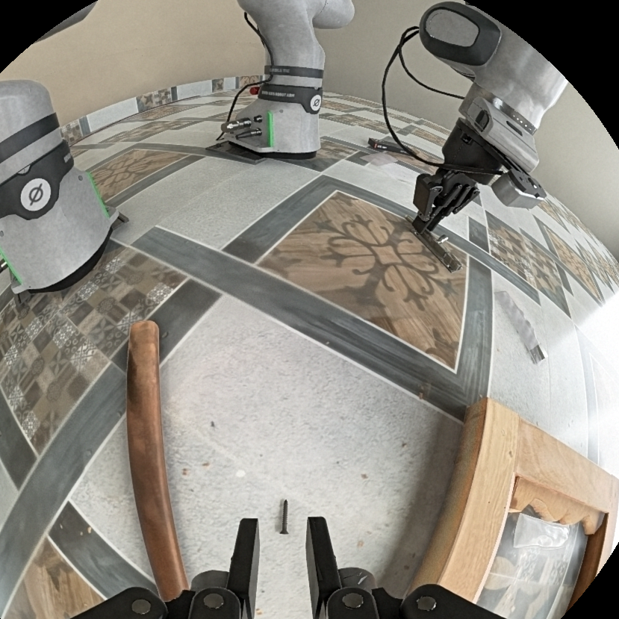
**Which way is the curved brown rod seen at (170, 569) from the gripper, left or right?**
Left, that's it.

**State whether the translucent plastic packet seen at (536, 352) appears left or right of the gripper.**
Looks like right.

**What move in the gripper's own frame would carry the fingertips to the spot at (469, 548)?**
14.3cm to the right, 8.2cm down and 3.5cm forward to reach the spot at (469, 548).

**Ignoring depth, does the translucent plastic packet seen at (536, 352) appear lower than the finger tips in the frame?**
No.

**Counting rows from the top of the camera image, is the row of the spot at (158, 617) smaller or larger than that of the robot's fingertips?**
The row number is larger for the spot at (158, 617).

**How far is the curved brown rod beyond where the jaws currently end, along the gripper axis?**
Approx. 3.5cm.

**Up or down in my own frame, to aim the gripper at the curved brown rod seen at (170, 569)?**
For pointing at the curved brown rod seen at (170, 569), the required vertical shift in the end effector's frame is down.

